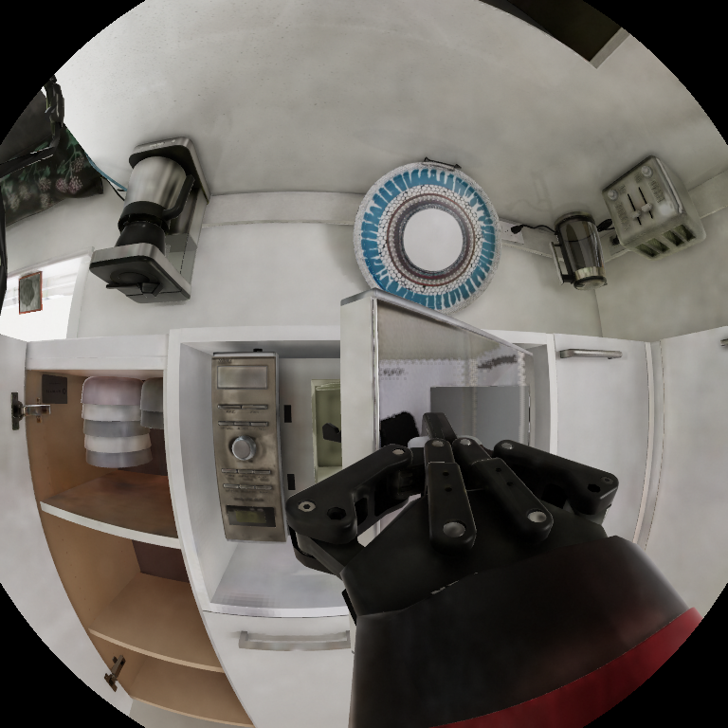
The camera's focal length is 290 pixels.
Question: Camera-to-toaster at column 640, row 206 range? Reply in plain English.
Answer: The camera sees the toaster at column 640, row 206 at a depth of 457 millimeters.

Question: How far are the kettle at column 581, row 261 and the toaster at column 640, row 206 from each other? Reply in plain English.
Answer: The estimated distance from the toaster at column 640, row 206 to the kettle at column 581, row 261 is 301 millimeters.

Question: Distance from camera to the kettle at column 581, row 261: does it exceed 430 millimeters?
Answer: Yes.

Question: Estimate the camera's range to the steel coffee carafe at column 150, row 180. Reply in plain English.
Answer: The estimated depth of the steel coffee carafe at column 150, row 180 from the camera is 435 millimeters.

